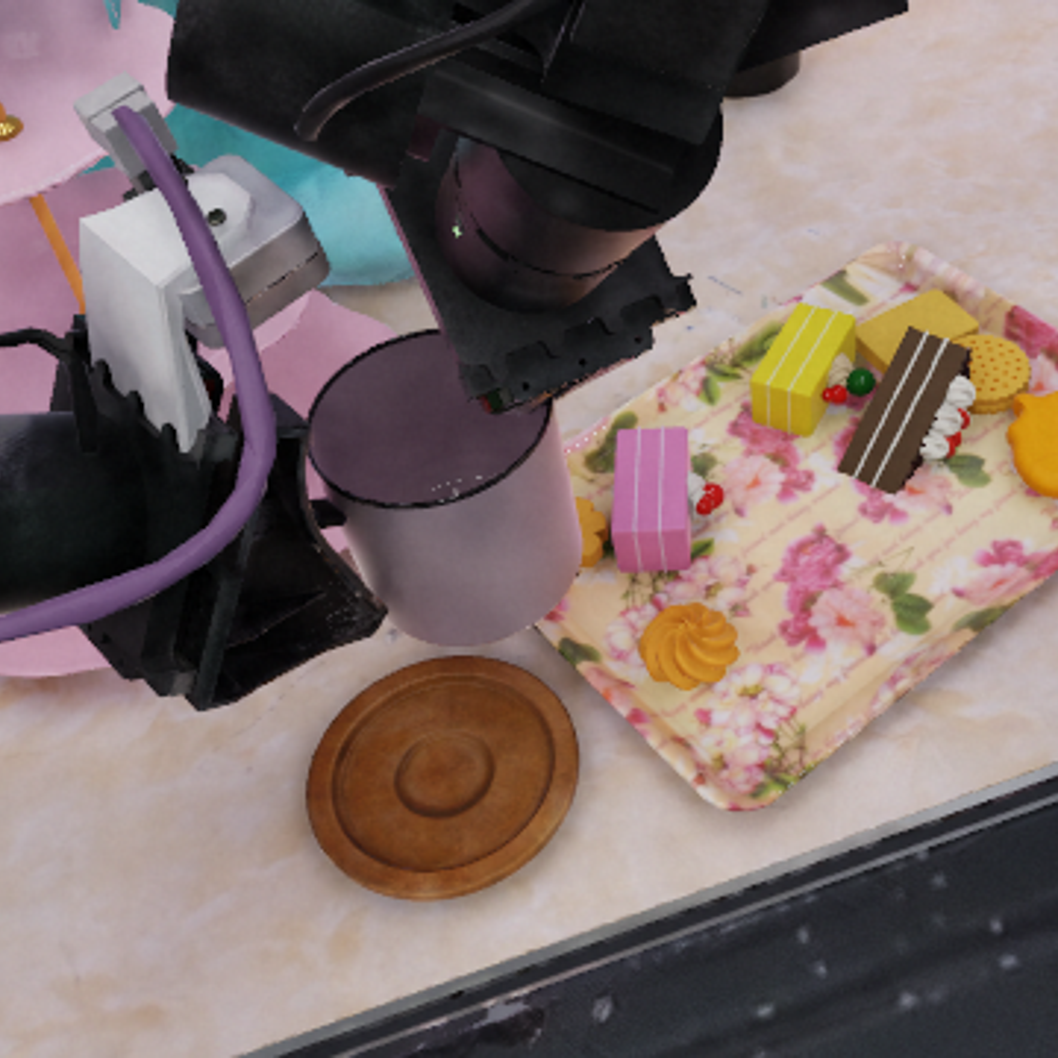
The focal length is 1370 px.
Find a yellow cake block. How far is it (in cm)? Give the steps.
Pixel: (783, 377)
Edge pixels: (782, 431), (854, 315)
Span in pixels = sqrt((854 - 782)^2 + (431 - 315)^2) = 137 px
True span: about 7.0 cm
Distance from the camera = focal length * true span / span in pixels = 1370 * 7.0 / 137 = 70.0 cm
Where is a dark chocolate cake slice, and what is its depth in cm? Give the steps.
Pixel: (891, 454)
Edge pixels: (881, 490), (955, 344)
Span in pixels = sqrt((955 - 881)^2 + (490 - 344)^2) = 164 px
True span: about 7.7 cm
Distance from the camera = focal length * true span / span in pixels = 1370 * 7.7 / 164 = 64.3 cm
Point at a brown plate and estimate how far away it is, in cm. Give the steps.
Pixel: (480, 753)
Edge pixels: (317, 841), (569, 715)
Span in pixels = sqrt((569 - 317)^2 + (841 - 715)^2) = 282 px
True span: about 11.0 cm
Distance from the camera = focal length * true span / span in pixels = 1370 * 11.0 / 282 = 53.4 cm
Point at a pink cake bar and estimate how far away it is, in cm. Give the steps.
Pixel: (665, 495)
Edge pixels: (668, 426), (668, 569)
Span in pixels = 569 - 426 = 143 px
True span: about 6.9 cm
Distance from the camera = focal length * true span / span in pixels = 1370 * 6.9 / 143 = 66.1 cm
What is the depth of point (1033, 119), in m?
0.832
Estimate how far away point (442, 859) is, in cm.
53.1
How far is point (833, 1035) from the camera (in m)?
0.484
